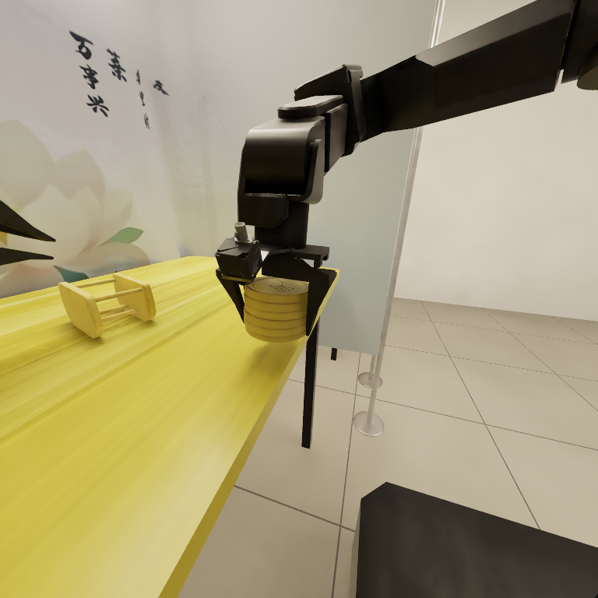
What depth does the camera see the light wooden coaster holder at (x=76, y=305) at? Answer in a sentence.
The z-distance from the camera to the light wooden coaster holder at (x=76, y=305) is 32.4 centimeters.
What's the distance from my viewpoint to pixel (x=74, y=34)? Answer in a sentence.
Pixel (x=74, y=34) appears at a camera distance of 51.7 centimeters.
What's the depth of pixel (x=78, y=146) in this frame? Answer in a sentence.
From where the picture was taken, pixel (x=78, y=146) is about 54.7 centimeters away.
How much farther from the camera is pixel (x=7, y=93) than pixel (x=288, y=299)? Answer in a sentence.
Relative to the camera, pixel (x=7, y=93) is deeper than pixel (x=288, y=299) by 19.0 centimeters.
